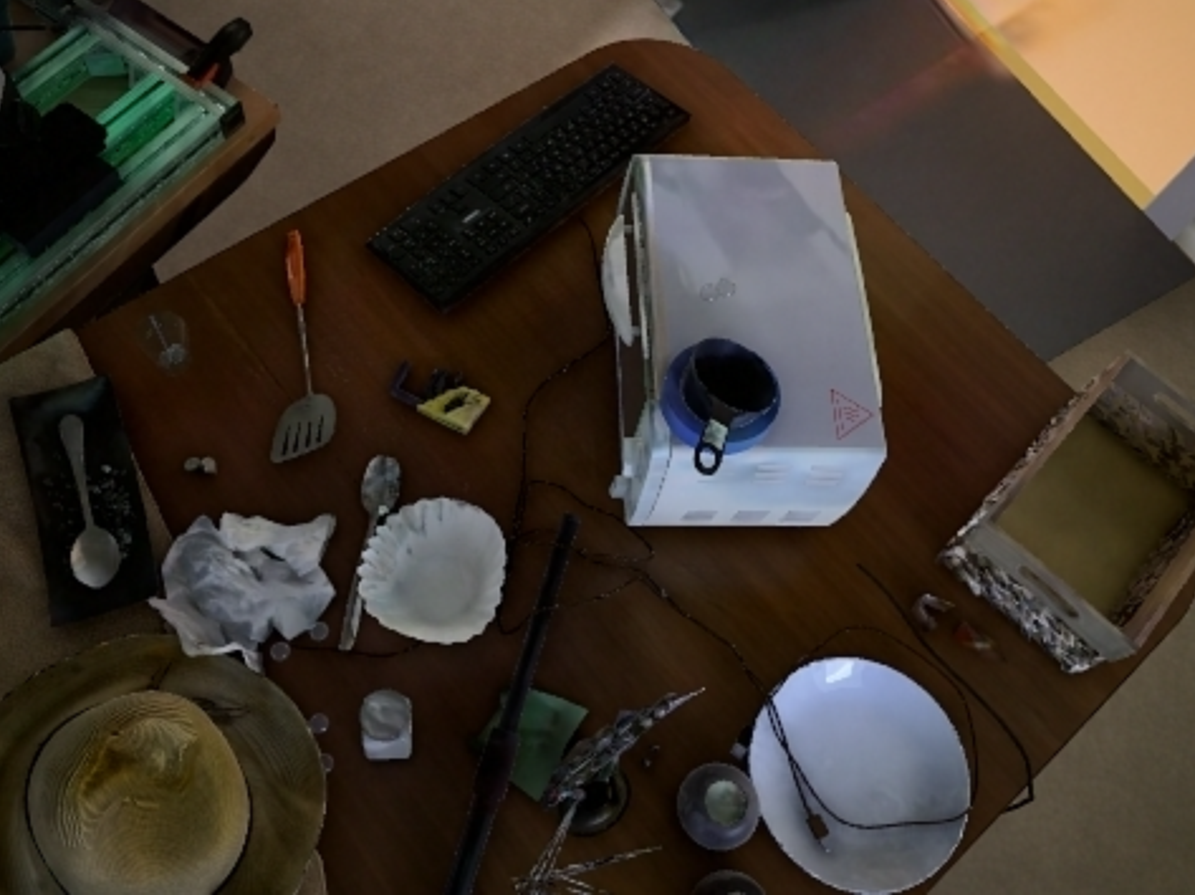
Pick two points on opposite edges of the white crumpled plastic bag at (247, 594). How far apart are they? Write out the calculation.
Physical size ≈ 16.4 cm
Edge pixels: (166, 594), (336, 594)
Size in the image = 336 - 166 = 170 px
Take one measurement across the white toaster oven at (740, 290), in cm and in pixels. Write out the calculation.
Physical size ≈ 38.8 cm
Edge pixels: (736, 156), (749, 525)
Size in the image = sqrt((749 - 736)^2 + (525 - 156)^2) = 369 px
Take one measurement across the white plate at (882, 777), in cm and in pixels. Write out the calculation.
Physical size ≈ 21.9 cm
Edge pixels: (750, 776), (967, 776)
Size in the image = 967 - 750 = 217 px
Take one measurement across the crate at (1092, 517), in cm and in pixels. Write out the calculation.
Physical size ≈ 21.3 cm
Edge pixels: (1028, 447), (1187, 581)
Size in the image = sqrt((1187 - 1028)^2 + (581 - 447)^2) = 208 px
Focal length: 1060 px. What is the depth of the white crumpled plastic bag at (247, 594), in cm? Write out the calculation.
Distance from the camera = focal length * physical size / size in the image = 1060 * 16.4 / 170 = 102.3 cm
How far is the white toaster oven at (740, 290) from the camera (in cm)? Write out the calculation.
Distance from the camera = focal length * physical size / size in the image = 1060 * 38.8 / 369 = 111.5 cm
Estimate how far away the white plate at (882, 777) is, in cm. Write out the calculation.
Distance from the camera = focal length * physical size / size in the image = 1060 * 21.9 / 217 = 107.0 cm
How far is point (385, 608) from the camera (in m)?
1.047
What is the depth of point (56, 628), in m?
1.026
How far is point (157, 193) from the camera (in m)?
1.302
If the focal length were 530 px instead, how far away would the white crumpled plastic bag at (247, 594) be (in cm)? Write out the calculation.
Distance from the camera = focal length * physical size / size in the image = 530 * 16.4 / 170 = 51.1 cm
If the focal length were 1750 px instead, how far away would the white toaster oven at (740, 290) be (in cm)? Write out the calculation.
Distance from the camera = focal length * physical size / size in the image = 1750 * 38.8 / 369 = 184.0 cm
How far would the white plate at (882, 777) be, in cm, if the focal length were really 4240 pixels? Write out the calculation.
Distance from the camera = focal length * physical size / size in the image = 4240 * 21.9 / 217 = 427.9 cm
